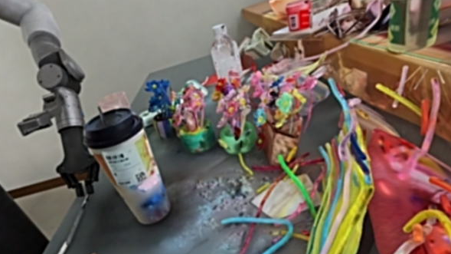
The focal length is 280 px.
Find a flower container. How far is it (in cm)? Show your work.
Position in the image: (274, 103)
Opposite edges: (253, 119), (300, 116)
Apparent size = √((300 − 253)² + (119 − 116)²) = 47 px
Physical size ≈ 7.8 cm
Depth = focal length × physical size / apparent size = 280 × 7.8 / 47 = 46.5 cm
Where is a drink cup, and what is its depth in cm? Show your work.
Position in the image: (136, 173)
Opposite edges: (115, 188), (158, 171)
Apparent size = √((158 − 115)² + (188 − 171)²) = 46 px
Physical size ≈ 6.9 cm
Depth = focal length × physical size / apparent size = 280 × 6.9 / 46 = 42.0 cm
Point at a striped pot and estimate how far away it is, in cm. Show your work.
Position in the image: (165, 128)
Opposite edges: (156, 81), (165, 140)
Apparent size = √((165 − 156)² + (140 − 81)²) = 60 px
Physical size ≈ 15.3 cm
Depth = focal length × physical size / apparent size = 280 × 15.3 / 60 = 71.4 cm
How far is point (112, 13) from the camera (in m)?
1.737
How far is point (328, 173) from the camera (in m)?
0.373
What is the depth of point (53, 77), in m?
0.589
